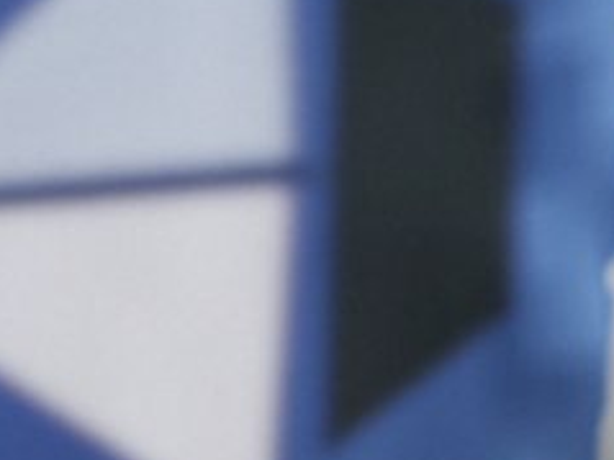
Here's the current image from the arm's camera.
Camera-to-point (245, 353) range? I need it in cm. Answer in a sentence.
Its depth is about 11 cm.
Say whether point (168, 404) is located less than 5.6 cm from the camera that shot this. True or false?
False.
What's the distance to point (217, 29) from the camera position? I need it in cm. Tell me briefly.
Approximately 10 cm.
